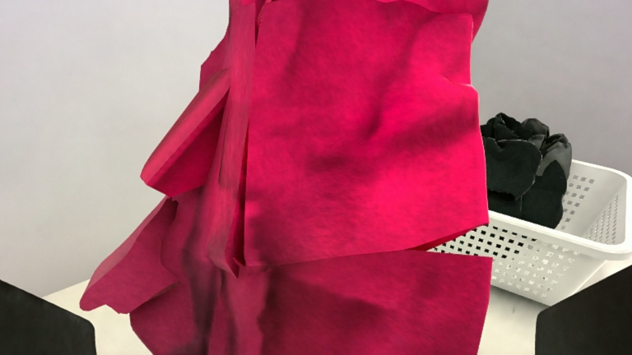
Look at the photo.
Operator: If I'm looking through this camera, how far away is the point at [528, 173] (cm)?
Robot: ~63.5 centimetres.
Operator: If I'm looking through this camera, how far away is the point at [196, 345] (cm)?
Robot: ~15.8 centimetres.
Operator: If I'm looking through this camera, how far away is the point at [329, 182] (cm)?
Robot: ~12.1 centimetres.
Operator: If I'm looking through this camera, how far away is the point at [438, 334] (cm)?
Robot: ~10.9 centimetres.
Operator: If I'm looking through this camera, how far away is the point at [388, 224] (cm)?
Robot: ~11.7 centimetres.
